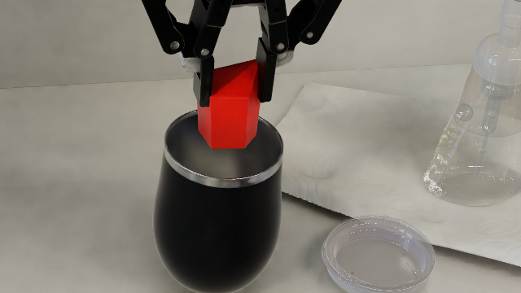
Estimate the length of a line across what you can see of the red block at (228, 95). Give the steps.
Real size ≈ 5.3 cm
Endpoints: (227, 66), (230, 148)
Apparent size = sqrt((230 - 227)^2 + (148 - 66)^2) = 82 px
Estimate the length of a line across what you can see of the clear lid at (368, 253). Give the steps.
Real size ≈ 8.2 cm
Endpoints: (321, 253), (434, 253)
Apparent size = 434 - 321 = 113 px
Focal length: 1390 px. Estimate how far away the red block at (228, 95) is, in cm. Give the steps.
Distance = focal length * real size / apparent size = 1390 * 5.3 / 82 = 89.8 cm
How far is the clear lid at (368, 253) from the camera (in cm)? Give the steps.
Distance = focal length * real size / apparent size = 1390 * 8.2 / 113 = 100.9 cm
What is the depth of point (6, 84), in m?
1.14
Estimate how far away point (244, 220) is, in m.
0.91
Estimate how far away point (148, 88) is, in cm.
115.8
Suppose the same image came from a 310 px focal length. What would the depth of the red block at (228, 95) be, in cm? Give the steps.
Distance = focal length * real size / apparent size = 310 * 5.3 / 82 = 20.0 cm
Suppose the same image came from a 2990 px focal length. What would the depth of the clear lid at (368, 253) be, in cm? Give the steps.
Distance = focal length * real size / apparent size = 2990 * 8.2 / 113 = 217.0 cm
